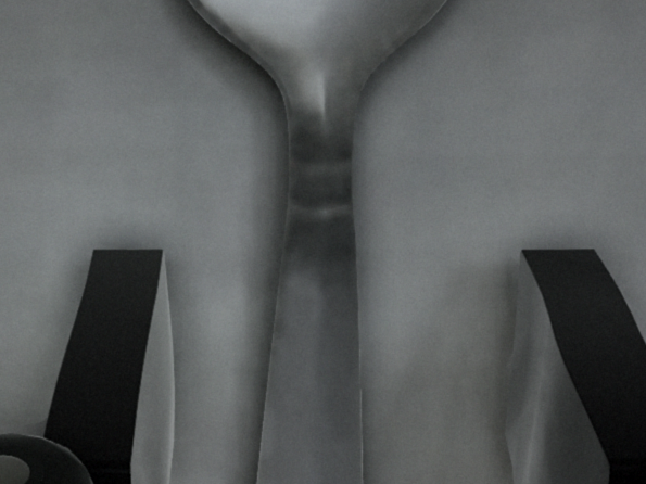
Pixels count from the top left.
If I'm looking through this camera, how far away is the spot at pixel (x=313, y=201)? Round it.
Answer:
12 cm
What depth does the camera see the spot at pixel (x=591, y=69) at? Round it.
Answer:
13 cm
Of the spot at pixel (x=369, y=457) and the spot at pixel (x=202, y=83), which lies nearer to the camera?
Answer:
the spot at pixel (x=202, y=83)
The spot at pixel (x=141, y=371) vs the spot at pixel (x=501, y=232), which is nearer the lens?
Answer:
the spot at pixel (x=141, y=371)
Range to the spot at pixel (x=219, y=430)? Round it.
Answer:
15 cm
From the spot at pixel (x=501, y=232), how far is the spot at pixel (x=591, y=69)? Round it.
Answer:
2 cm
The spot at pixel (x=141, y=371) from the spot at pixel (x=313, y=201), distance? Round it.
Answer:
3 cm
